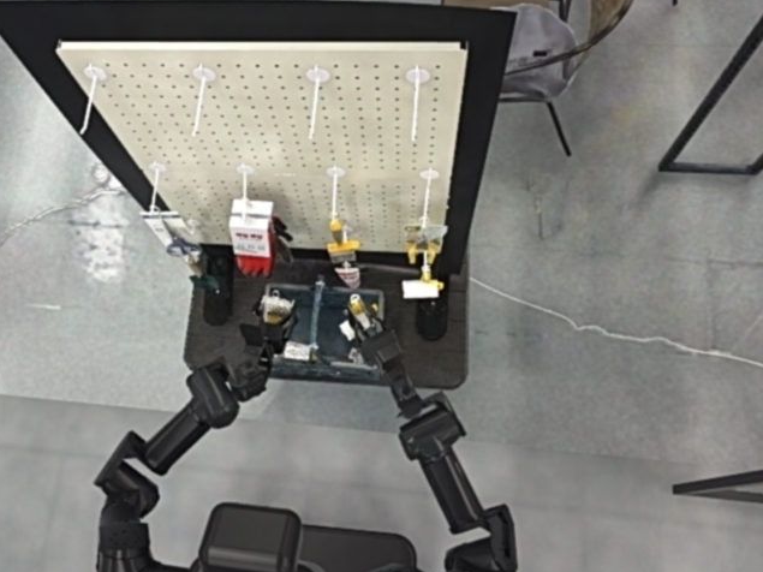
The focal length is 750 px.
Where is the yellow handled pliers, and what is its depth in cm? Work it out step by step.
Position in the image: (422, 238)
Opposite edges: (405, 244), (440, 244)
Size in the image = 440 − 405 = 35 px
Real size ≈ 7.1 cm
Depth = focal length × real size ÷ size in the image = 750 × 7.1 ÷ 35 = 152.1 cm
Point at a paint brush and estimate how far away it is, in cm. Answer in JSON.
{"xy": [344, 252], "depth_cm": 155.9}
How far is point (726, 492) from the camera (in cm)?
237.5
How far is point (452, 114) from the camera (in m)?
1.177
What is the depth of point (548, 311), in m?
2.668
